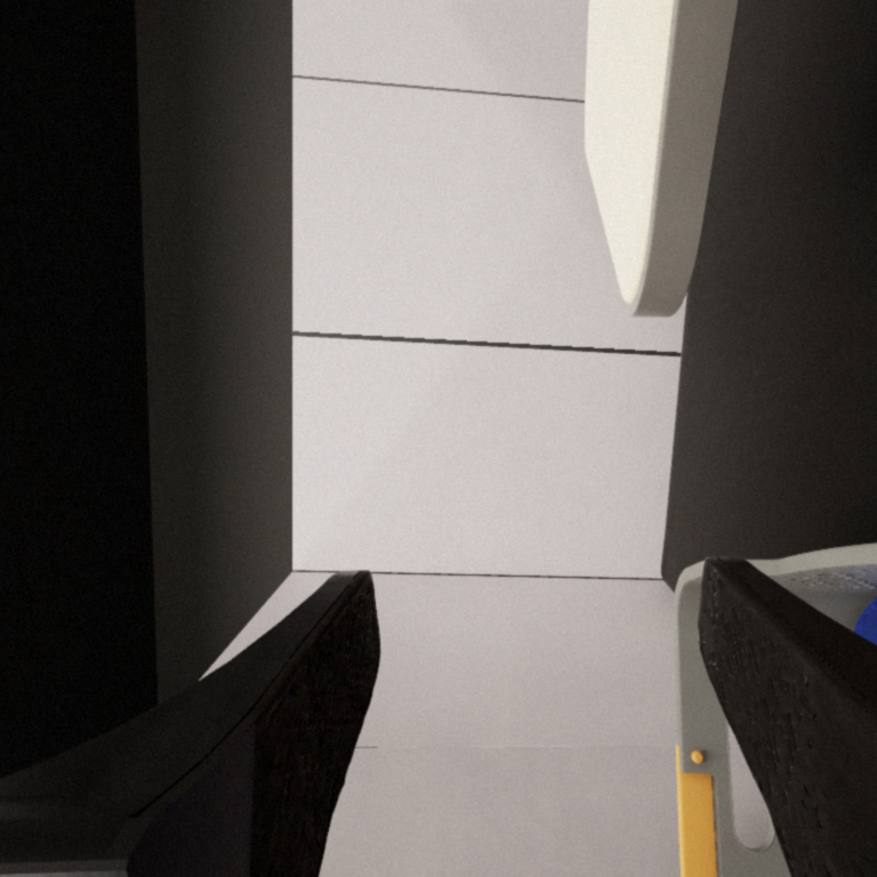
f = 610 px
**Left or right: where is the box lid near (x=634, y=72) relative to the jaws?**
Right.

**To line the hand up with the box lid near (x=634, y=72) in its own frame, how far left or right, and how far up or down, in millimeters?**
Right: 36 mm, up: 119 mm.

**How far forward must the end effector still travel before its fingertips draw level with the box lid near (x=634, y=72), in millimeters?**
131 mm.

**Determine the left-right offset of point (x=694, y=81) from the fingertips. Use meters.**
Right: 0.04 m.

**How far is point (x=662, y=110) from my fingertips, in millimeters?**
132 mm.

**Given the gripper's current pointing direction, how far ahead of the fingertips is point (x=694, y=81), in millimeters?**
74 mm.

